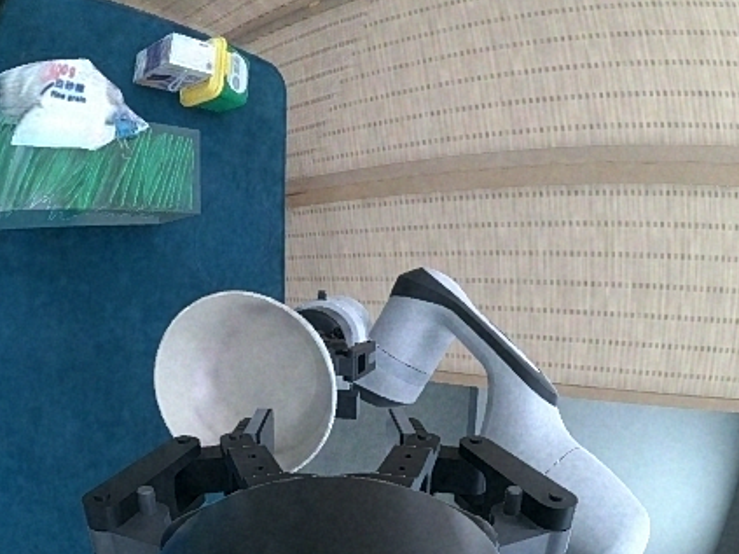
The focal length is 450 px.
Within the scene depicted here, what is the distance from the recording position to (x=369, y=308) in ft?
3.67

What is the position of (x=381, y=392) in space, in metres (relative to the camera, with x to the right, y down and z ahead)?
(0.015, 0.137, 0.519)

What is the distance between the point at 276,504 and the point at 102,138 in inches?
15.90

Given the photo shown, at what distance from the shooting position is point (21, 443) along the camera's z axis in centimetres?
34.0

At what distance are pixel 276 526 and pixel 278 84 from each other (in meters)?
0.74

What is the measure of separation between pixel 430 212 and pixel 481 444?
0.87 metres

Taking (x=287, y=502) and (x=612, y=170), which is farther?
(x=612, y=170)

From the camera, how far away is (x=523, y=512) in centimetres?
10.8

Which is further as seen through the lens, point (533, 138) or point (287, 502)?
point (533, 138)

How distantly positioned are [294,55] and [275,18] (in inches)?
5.12

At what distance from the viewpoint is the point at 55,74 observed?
0.33m

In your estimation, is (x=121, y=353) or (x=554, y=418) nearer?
(x=554, y=418)

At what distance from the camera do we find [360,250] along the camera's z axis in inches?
43.24

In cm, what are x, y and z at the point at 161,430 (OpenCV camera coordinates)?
(-26.4, 19.4, 50.0)

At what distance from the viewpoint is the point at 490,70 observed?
841mm

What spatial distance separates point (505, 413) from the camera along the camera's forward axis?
15.25 inches

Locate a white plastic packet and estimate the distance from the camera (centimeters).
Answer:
(82, 116), 32.6 centimeters

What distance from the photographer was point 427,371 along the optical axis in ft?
1.73
